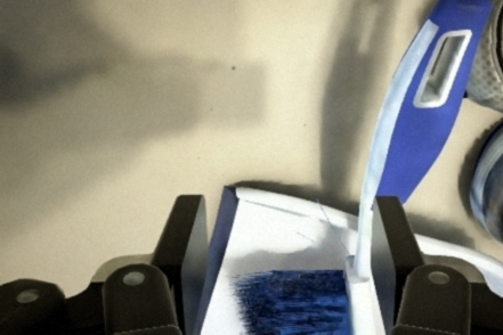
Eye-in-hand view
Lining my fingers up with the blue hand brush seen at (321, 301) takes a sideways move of 1.5 cm right.
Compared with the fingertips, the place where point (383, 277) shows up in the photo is lower.
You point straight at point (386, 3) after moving 4.5 cm right and 3.5 cm up.
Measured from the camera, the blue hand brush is 30.9 cm away.
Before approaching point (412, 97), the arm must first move 4.6 cm right and 1.1 cm up.
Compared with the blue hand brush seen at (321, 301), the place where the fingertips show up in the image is higher.
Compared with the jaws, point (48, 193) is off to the left.
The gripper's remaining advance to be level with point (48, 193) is 14.1 cm.
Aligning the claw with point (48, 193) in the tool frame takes 12.2 cm left and 5.7 cm down.
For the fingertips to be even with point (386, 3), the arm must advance 15.3 cm.
